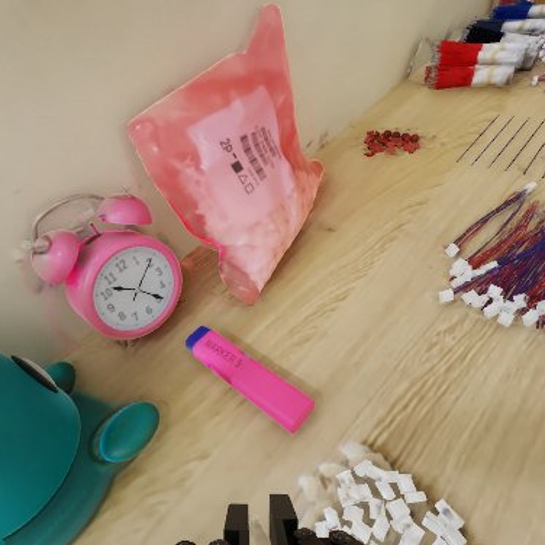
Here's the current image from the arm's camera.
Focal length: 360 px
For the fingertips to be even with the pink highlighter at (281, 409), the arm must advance 9 cm.
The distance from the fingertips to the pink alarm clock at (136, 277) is 20 cm.
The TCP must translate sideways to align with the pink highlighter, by 2 cm right.
